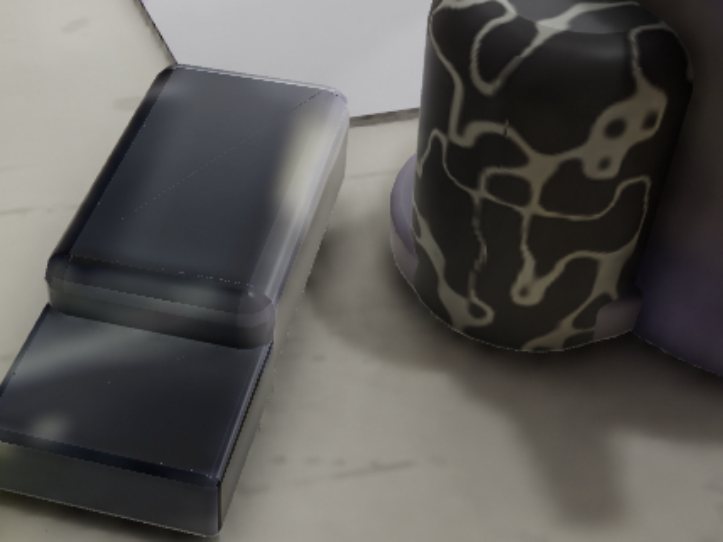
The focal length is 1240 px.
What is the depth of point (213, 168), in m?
0.248
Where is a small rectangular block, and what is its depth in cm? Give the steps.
Pixel: (191, 284)
Endpoints: (54, 248), (288, 332)
Apparent size = sqrt((288 - 54)**2 + (332 - 248)**2) = 249 px
Physical size ~ 4.7 cm
Depth = focal length * physical size / apparent size = 1240 * 4.7 / 249 = 23.4 cm
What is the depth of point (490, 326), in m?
0.244
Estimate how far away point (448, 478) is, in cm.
22.6
